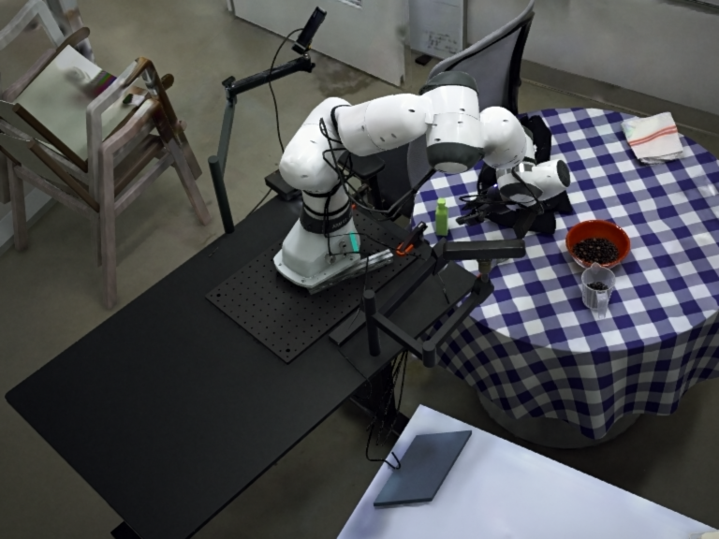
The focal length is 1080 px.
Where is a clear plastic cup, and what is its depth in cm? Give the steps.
Location: (608, 278)
Opposite edges: (589, 308), (602, 266)
Span in the image = √((602 - 589)² + (308 - 266)²) = 44 px
Real span ≈ 11.0 cm
Distance from the camera = focal length × real span / span in the image = 1080 × 11.0 / 44 = 270.0 cm
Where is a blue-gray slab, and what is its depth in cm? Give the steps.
Location: (418, 473)
Opposite edges: (402, 456), (443, 481)
Span in the image = √((443 - 402)² + (481 - 456)²) = 48 px
Real span ≈ 11.2 cm
Distance from the camera = focal length × real span / span in the image = 1080 × 11.2 / 48 = 252.0 cm
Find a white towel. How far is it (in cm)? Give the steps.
Location: (648, 142)
Opposite edges: (628, 145), (677, 132)
Span in the image = √((677 - 628)² + (145 - 132)²) = 51 px
Real span ≈ 14.0 cm
Distance from the camera = focal length × real span / span in the image = 1080 × 14.0 / 51 = 296.5 cm
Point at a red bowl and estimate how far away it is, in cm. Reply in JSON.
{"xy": [606, 230], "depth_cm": 285.9}
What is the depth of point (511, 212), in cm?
294.3
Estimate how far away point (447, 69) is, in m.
2.91
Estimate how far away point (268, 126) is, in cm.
444.0
